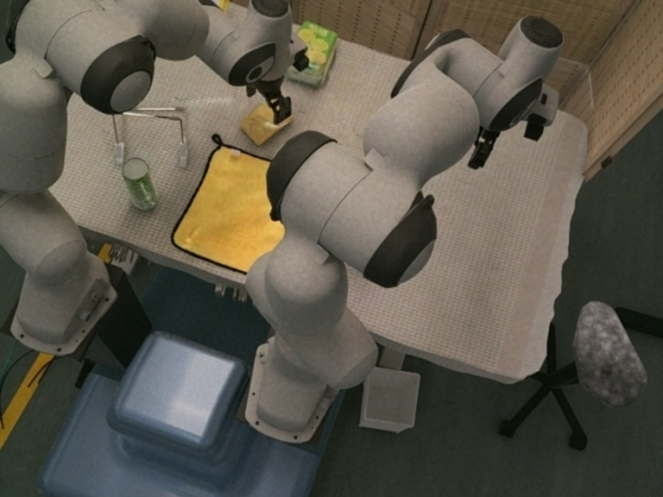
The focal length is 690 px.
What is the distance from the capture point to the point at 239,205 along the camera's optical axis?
1.534 m

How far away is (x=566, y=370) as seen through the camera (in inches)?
77.28

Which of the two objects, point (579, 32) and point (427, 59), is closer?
point (427, 59)

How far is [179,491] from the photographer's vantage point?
5.592 feet

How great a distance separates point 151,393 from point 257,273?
431 millimetres

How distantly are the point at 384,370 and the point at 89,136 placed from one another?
40.25 inches

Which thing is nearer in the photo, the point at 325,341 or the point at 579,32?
the point at 325,341

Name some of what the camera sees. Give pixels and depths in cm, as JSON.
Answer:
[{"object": "office chair", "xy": [624, 380], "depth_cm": 175.4}, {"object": "wire rack", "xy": [119, 147], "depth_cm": 152.6}, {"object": "green can", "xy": [144, 185], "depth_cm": 141.7}, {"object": "grey storage box", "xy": [389, 405], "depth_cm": 213.3}]

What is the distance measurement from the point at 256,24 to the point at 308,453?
1.078 meters

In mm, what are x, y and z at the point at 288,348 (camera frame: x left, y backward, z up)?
(72, -1160, -169)

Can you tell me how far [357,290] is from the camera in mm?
1485

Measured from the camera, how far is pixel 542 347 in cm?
147.3

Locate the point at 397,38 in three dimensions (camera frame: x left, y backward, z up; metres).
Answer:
(-0.197, -2.042, 0.626)

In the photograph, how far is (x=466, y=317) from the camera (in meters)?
1.484

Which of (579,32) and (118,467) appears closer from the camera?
(118,467)

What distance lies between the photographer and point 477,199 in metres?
1.600

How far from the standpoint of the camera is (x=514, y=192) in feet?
5.301

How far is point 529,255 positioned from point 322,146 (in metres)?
0.906
